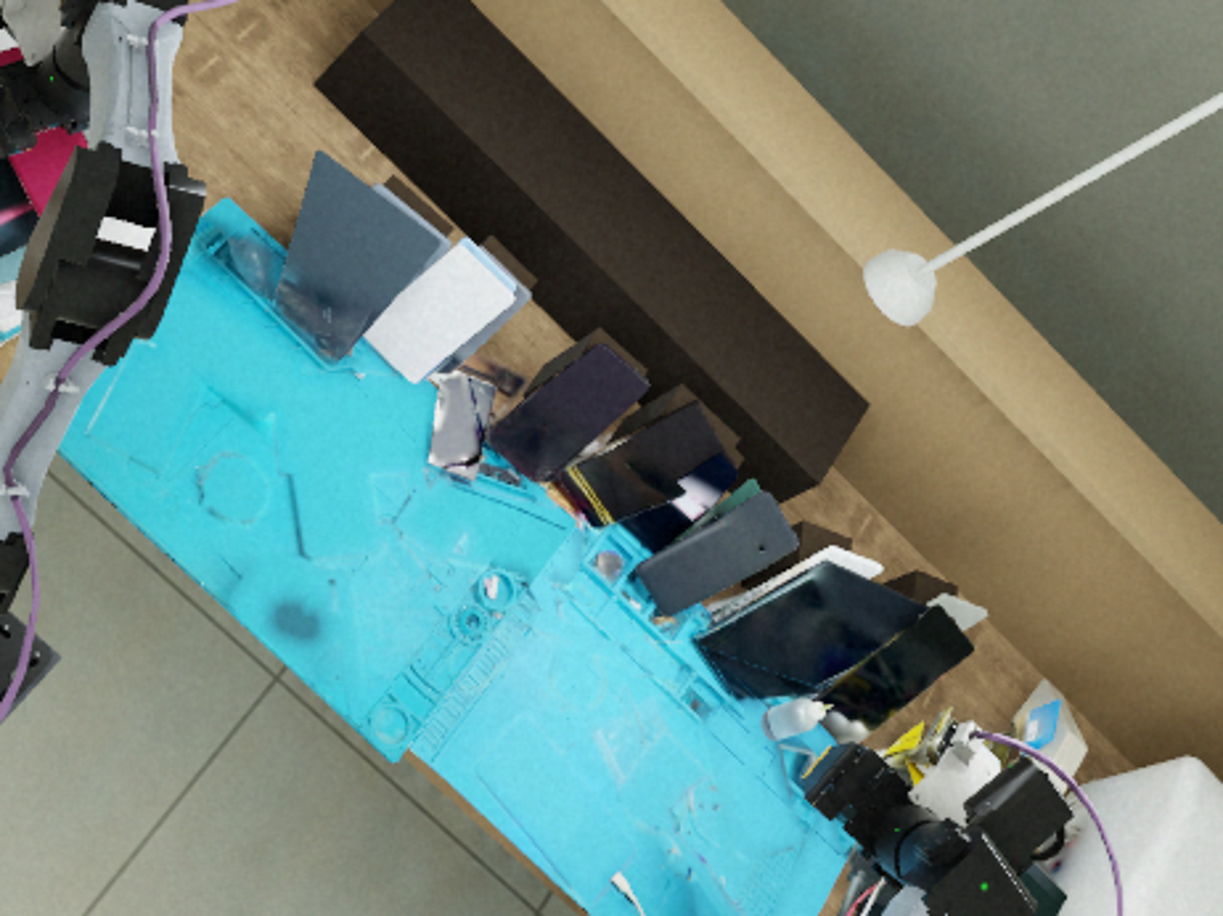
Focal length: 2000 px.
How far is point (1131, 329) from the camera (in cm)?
304.5
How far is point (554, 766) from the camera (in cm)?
185.4
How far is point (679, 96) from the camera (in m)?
1.922
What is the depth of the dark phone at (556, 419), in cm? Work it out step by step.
Actual size ≈ 15.2 cm
Edge pixels: (510, 463), (622, 360)
Apparent size = √((622 - 510)² + (463 - 360)²) = 152 px
Depth = focal length × actual size / apparent size = 2000 × 15.2 / 152 = 200.0 cm
